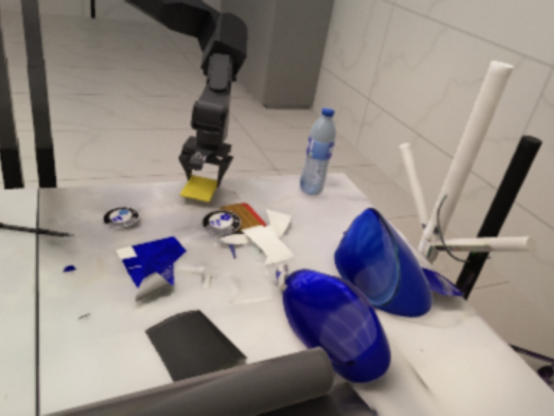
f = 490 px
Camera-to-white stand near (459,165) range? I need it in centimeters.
103.4 cm

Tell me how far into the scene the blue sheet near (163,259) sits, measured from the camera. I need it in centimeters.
93.3 cm

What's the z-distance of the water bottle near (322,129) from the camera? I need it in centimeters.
114.5 cm

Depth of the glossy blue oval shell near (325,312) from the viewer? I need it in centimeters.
80.8 cm

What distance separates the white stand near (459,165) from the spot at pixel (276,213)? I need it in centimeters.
41.8 cm

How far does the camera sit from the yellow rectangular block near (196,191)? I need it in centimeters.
113.2 cm

